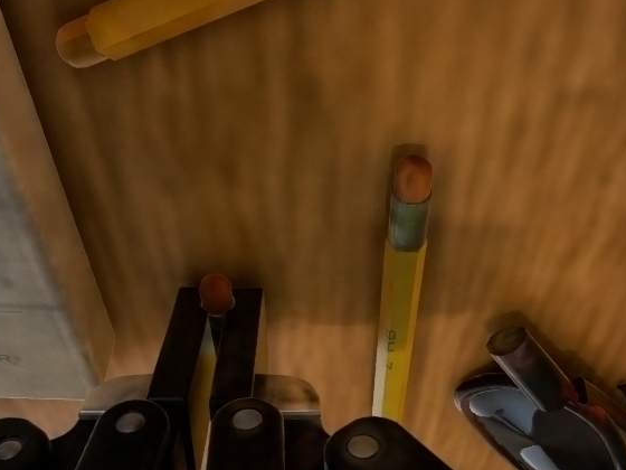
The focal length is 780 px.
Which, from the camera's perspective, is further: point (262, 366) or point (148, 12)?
point (262, 366)

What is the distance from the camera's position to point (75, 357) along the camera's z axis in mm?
160

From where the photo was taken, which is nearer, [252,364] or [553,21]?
[553,21]

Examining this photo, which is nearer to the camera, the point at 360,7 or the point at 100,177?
the point at 360,7

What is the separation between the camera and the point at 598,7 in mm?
112

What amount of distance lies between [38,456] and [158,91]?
60 millimetres

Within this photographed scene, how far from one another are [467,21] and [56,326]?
0.095 m

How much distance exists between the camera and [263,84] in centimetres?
12.6

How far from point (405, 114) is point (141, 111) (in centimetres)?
4.4

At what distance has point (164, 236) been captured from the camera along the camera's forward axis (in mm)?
157

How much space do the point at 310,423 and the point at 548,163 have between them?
61mm

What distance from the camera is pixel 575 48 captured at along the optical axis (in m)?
0.118

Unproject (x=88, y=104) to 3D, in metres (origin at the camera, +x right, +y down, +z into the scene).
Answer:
(-0.038, -0.022, 0.131)

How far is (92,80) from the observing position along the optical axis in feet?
0.416

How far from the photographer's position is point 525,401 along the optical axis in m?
0.184

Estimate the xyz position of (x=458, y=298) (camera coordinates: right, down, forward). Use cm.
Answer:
(3.2, 1.4, 16.8)

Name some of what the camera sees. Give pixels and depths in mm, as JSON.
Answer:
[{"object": "long yellow pencil", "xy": [389, 404], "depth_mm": 188}, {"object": "black sunglasses", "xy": [597, 456], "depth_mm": 191}]

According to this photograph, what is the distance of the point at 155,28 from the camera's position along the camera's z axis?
0.107 metres
